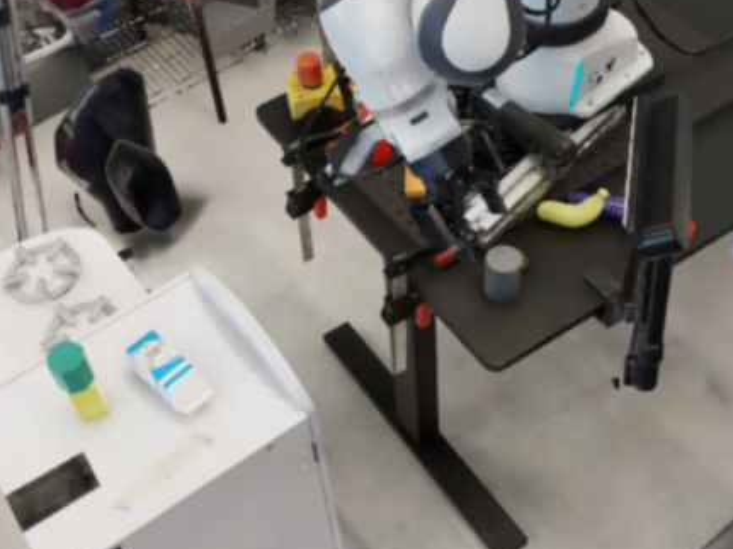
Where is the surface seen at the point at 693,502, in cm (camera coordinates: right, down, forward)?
(60.1, 42.0, 178.4)

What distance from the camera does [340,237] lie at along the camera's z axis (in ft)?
7.36

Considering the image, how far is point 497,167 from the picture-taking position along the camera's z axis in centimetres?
111.4

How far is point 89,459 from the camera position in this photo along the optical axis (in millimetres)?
972

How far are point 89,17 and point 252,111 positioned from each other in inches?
21.73

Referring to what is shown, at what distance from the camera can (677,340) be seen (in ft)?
6.59

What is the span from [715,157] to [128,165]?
1181mm

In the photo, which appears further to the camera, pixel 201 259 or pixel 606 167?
pixel 201 259

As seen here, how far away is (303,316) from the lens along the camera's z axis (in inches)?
82.72

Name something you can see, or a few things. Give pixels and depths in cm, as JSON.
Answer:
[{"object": "green octagonal block", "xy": [67, 371], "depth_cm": 92.4}, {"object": "yellow toy banana", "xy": [590, 213], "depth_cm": 125.5}, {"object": "toy cabinet", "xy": [230, 308], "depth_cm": 103.9}, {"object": "grey cylinder", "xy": [511, 262], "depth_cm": 116.7}, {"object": "black cylinder", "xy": [533, 130], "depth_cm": 127.7}, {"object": "blue white box", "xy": [162, 376], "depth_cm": 98.5}]

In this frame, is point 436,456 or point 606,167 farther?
point 436,456

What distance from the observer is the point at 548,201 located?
1273 millimetres

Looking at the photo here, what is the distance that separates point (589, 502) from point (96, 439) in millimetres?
1098

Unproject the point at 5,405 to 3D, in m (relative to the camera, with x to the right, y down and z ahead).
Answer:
(-0.397, 0.145, 1.020)

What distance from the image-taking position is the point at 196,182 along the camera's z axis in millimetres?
2389

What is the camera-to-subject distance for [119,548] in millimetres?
921

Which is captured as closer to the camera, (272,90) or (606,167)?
(606,167)

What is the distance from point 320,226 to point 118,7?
948mm
